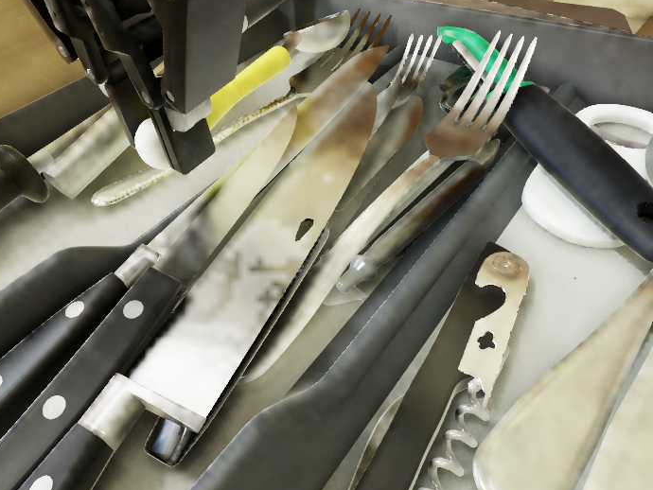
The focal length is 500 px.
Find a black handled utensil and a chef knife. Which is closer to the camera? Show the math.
Black handled utensil: pixel (605, 201), depth ~ 19.3 cm
Chef knife: pixel (196, 346), depth ~ 17.1 cm
Compare the depths: 17.1 < 19.3
Closer: chef knife
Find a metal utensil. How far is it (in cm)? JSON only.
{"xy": [317, 279], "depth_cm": 19.7}
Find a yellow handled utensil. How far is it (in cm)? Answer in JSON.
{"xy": [310, 41], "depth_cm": 31.3}
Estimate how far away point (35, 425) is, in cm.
15.5
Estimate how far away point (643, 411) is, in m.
0.146
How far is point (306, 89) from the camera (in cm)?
31.9
